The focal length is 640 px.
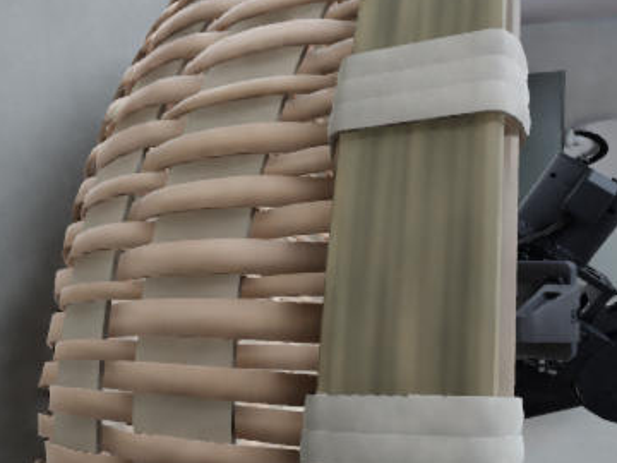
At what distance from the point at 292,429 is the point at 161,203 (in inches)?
1.22

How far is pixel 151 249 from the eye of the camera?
74 mm

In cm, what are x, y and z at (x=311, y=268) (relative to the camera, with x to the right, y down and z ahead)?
(0.0, 0.4, 6.6)

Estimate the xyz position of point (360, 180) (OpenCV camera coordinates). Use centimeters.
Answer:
(0.5, -0.5, 6.2)

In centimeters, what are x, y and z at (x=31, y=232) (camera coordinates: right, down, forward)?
(-5.6, 0.0, 12.8)

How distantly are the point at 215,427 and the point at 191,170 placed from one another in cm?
3.0

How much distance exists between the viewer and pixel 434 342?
0.183ft

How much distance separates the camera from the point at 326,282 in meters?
0.060

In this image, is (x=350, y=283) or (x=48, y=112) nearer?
(x=350, y=283)

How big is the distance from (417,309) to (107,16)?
0.423 ft

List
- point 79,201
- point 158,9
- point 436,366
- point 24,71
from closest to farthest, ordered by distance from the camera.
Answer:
point 436,366
point 79,201
point 24,71
point 158,9

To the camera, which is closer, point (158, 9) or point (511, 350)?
point (511, 350)

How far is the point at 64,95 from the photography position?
0.140 meters

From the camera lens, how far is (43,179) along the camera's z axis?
13.2 centimetres

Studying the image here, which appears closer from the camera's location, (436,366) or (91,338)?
(436,366)

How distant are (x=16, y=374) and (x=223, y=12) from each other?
0.265ft

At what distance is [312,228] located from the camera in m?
0.065

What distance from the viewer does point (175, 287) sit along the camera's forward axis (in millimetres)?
72

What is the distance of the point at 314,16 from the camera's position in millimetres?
79

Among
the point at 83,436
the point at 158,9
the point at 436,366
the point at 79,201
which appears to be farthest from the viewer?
the point at 158,9

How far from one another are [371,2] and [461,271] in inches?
1.30

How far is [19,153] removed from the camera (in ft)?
0.411

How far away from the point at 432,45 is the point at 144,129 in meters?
0.040
